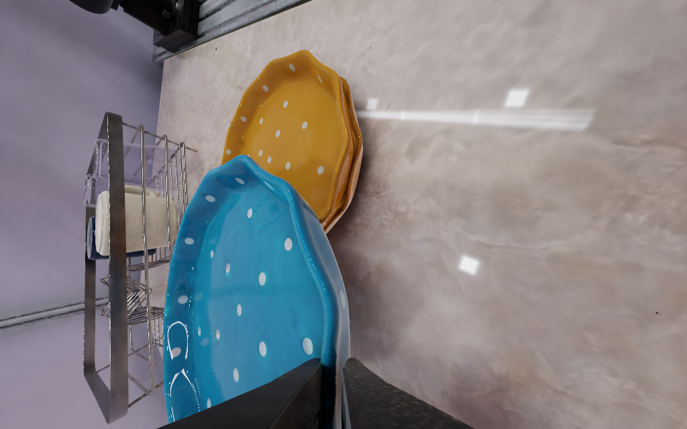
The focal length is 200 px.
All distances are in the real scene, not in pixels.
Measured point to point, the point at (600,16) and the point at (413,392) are 25 cm apart.
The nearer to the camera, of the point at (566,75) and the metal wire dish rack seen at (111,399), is the point at (566,75).
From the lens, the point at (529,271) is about 11 cm away.
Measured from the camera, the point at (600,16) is 10 cm away.
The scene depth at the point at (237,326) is 13 cm.
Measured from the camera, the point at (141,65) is 55 cm away.
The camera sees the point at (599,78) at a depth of 10 cm.
